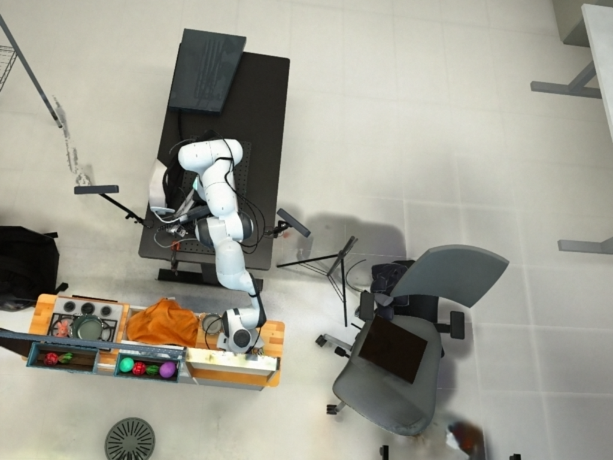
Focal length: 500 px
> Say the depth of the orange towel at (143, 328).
2.32 meters
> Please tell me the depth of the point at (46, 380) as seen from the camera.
2.67 meters
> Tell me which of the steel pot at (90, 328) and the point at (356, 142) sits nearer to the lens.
The steel pot at (90, 328)
